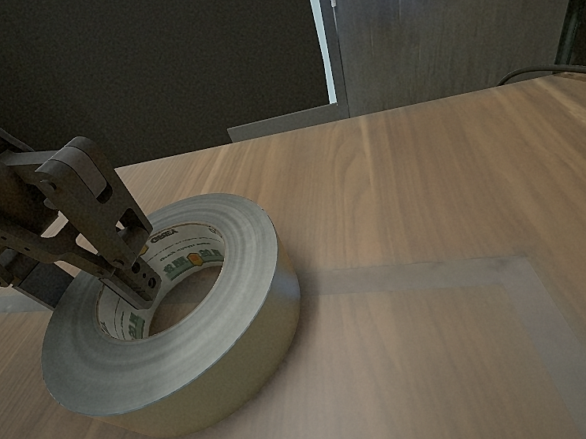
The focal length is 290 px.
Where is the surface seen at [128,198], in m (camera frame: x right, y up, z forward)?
(-0.078, 0.010, 0.137)

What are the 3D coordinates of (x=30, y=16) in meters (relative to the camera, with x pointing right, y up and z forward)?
(-1.196, 0.923, 1.296)

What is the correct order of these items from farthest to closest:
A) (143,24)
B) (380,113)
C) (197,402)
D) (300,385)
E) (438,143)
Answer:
(143,24), (380,113), (438,143), (300,385), (197,402)

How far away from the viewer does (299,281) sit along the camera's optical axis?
197 millimetres

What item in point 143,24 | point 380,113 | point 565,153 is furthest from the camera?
point 143,24

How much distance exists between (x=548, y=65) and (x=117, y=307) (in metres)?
0.428

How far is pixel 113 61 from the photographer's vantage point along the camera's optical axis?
142.7 centimetres

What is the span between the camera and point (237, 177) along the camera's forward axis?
31.3 cm

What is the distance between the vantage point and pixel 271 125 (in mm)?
1507

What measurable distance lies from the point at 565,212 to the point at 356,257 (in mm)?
130

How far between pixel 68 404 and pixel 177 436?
5.4 cm

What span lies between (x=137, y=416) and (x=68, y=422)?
93 millimetres

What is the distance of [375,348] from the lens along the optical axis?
15.5 cm

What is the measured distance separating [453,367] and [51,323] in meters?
0.216

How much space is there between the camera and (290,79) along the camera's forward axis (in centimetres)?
140.9

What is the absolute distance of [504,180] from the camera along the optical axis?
21.1cm

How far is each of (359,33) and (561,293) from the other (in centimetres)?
145.1

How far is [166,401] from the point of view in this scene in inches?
4.71

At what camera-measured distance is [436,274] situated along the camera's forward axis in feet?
0.573

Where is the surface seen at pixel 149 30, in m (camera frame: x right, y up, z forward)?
(-0.656, 0.864, 1.306)

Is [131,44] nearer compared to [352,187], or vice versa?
[352,187]

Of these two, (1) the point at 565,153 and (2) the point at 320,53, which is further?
(2) the point at 320,53
